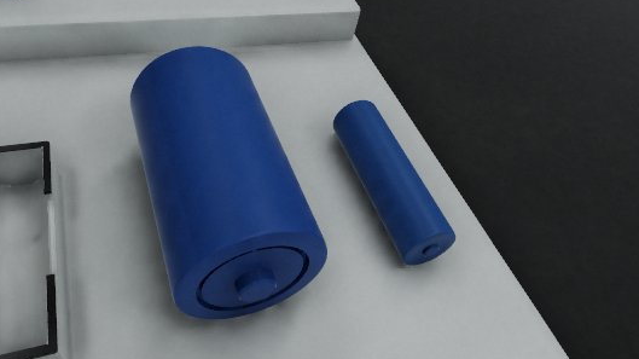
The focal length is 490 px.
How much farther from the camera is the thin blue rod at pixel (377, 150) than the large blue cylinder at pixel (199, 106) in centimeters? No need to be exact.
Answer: 3 centimetres
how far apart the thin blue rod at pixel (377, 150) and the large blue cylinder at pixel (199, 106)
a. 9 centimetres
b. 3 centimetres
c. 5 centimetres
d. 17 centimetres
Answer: c
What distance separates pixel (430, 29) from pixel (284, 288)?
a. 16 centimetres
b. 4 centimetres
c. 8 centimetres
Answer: a
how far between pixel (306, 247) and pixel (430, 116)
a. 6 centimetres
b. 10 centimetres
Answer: b
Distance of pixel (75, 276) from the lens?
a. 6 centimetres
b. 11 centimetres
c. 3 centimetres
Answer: b
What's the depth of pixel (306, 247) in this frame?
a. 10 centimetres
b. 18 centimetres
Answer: a
